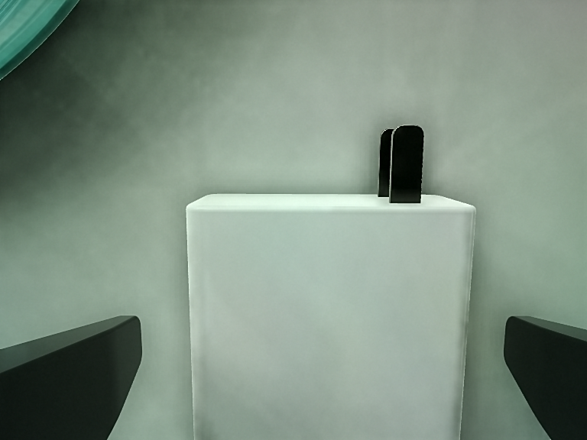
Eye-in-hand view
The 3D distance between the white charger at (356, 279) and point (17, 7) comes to 86 millimetres.
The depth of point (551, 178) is 109 millimetres.
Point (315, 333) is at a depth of 88 millimetres.
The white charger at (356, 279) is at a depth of 86 millimetres.
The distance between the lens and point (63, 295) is 114 millimetres.
